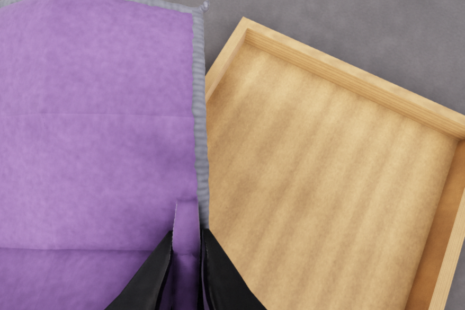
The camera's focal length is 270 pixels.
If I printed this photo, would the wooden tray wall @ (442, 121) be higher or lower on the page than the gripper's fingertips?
Higher.
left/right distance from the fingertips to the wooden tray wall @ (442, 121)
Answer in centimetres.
18.6 cm to the right.
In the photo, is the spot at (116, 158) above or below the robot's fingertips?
Above.
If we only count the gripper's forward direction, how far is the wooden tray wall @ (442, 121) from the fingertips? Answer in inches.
Approx. 4.1 in.
